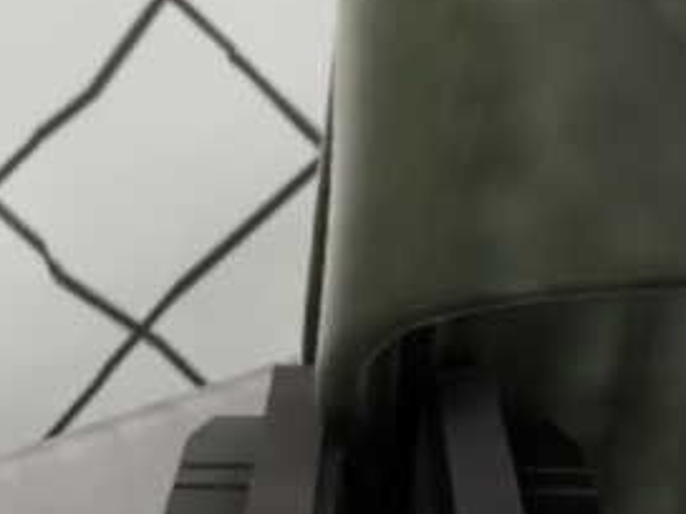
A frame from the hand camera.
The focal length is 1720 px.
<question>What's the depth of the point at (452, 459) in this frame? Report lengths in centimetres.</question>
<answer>~13.6 centimetres</answer>
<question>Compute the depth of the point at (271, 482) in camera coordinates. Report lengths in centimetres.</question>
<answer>~13.2 centimetres</answer>
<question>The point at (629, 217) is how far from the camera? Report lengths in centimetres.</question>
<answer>~10.7 centimetres</answer>
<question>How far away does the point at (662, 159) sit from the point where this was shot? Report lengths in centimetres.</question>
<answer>~10.6 centimetres</answer>
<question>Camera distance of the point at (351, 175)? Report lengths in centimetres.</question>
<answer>~12.2 centimetres</answer>
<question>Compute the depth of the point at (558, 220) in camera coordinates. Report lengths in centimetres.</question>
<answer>~10.9 centimetres</answer>
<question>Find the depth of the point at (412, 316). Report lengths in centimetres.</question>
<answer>~11.6 centimetres</answer>
